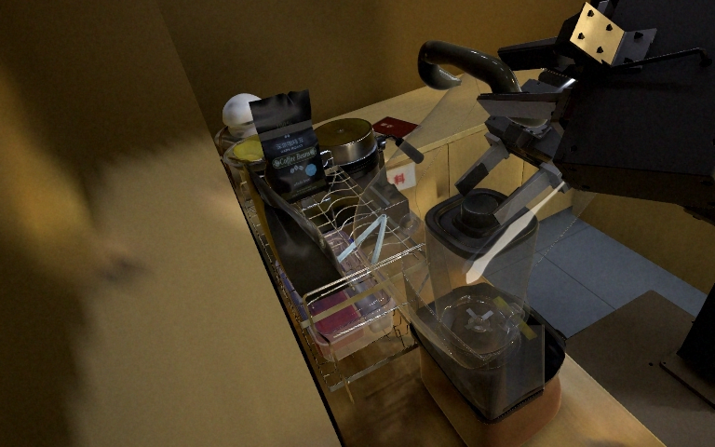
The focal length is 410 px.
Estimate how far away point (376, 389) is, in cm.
83.4
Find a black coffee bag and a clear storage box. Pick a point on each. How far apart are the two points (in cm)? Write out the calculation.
Black coffee bag: pixel (293, 132), depth ~ 85.8 cm
Clear storage box: pixel (375, 329), depth ~ 76.1 cm
Offset across the image ~ 41.6 cm
Depth offset = 85.8 - 76.1 = 9.7 cm
Straight-line distance = sqrt(offset across the image**2 + depth offset**2) = sqrt(41.6**2 + 9.7**2) = 42.7 cm
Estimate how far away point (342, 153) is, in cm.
104.8
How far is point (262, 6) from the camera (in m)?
1.585
